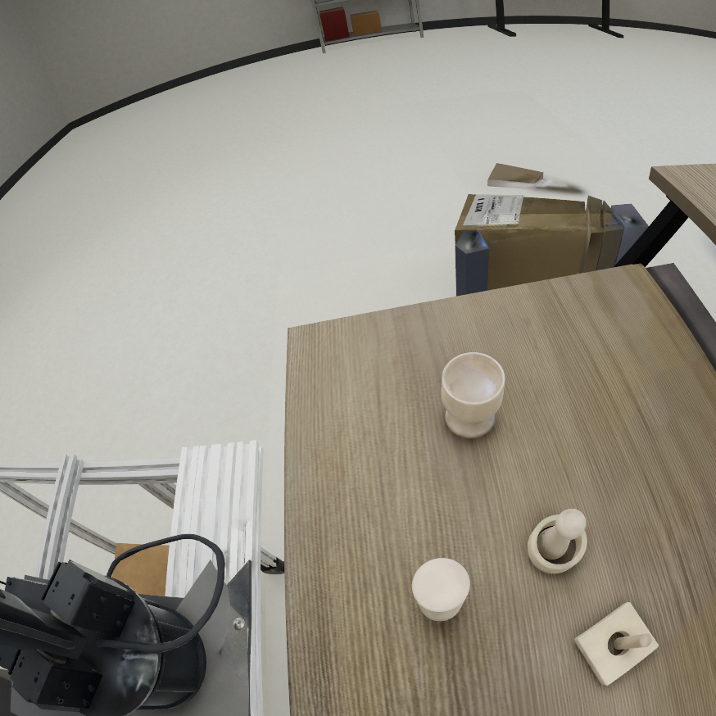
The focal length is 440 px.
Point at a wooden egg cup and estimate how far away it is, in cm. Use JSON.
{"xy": [477, 408], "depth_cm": 29.5}
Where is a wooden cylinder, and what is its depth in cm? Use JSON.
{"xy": [443, 594], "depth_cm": 18.3}
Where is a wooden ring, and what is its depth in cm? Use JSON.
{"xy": [543, 524], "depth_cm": 26.0}
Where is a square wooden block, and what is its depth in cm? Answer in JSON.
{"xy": [601, 660], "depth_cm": 18.7}
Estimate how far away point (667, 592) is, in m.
0.210
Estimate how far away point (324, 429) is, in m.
0.366
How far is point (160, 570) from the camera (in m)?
0.625
